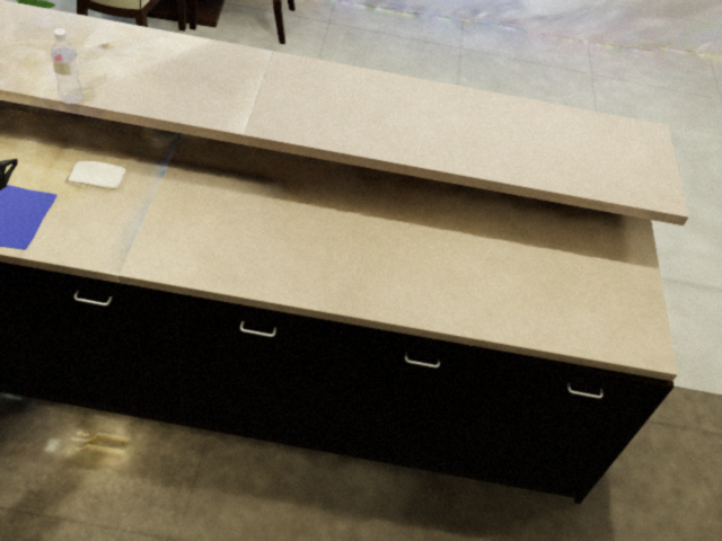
The white cloth at [81, 175] is at a depth of 2.42 m.
Between the spot at pixel [604, 414] and the spot at pixel [369, 458], the lens is nearest to the spot at pixel [604, 414].
distance from the cupboard door at [395, 390] to the spot at pixel [358, 428] is roughly 0.28 m
The camera is separated from the cupboard door at [395, 390] by 2.46 m.
